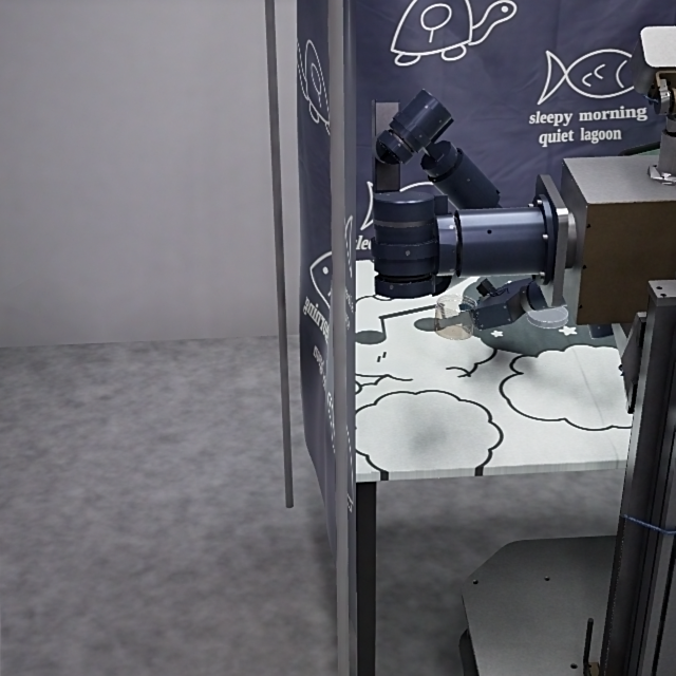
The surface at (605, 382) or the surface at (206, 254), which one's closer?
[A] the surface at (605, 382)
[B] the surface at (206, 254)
A
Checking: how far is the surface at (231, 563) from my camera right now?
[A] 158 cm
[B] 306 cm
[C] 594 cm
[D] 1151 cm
B
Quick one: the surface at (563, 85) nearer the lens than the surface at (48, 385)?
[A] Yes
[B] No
A
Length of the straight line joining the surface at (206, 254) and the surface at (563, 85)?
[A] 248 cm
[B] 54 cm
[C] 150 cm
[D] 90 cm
C
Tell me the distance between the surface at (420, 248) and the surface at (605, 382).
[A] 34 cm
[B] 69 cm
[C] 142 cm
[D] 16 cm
B
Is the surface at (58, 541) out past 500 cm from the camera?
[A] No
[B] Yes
A
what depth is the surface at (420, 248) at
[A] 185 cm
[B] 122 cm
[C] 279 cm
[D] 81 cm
A
